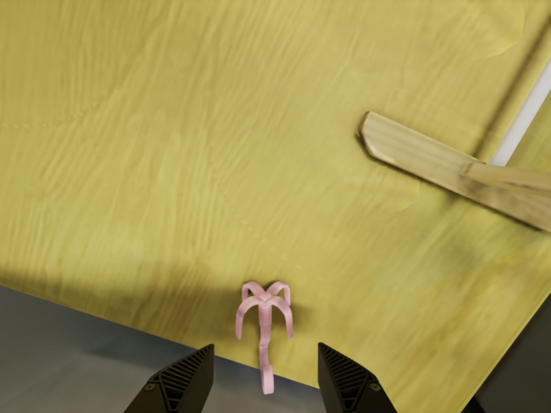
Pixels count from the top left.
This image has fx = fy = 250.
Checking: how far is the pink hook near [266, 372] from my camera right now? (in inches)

9.8

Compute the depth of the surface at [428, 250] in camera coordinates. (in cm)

25.9

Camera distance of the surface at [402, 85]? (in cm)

21.8

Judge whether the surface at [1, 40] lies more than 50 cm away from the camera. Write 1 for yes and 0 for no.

0

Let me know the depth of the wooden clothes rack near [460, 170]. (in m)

0.222

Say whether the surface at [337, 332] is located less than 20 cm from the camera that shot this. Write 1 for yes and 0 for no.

0

